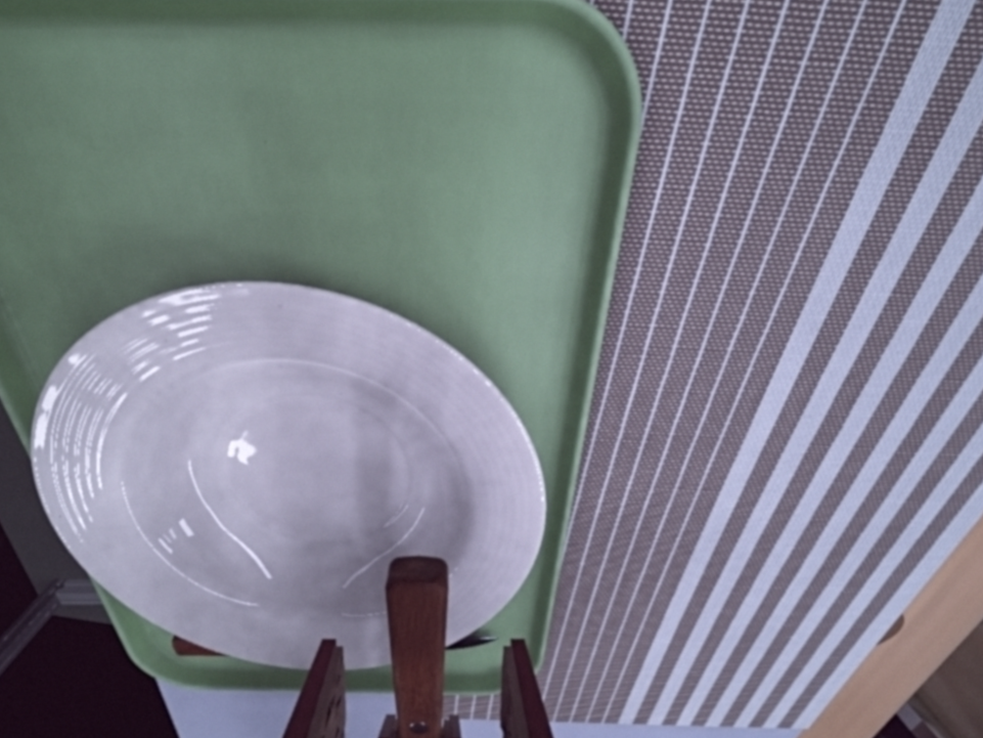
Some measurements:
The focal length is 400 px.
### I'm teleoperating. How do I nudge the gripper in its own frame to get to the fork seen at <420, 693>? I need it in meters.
You'd move 0.002 meters to the left, 0.020 meters down and 0.014 meters forward.

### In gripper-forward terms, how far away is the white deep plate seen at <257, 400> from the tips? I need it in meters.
0.091 meters.

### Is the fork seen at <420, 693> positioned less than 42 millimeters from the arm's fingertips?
Yep.

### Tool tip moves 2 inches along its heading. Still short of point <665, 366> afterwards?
Yep.

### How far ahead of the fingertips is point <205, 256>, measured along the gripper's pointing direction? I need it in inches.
Approximately 3.2 inches.

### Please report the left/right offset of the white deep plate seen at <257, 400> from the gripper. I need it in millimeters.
80 millimeters to the left, approximately.

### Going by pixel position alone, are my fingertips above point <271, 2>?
Nope.

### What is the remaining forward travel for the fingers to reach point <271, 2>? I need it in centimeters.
Around 5.3 centimeters to go.

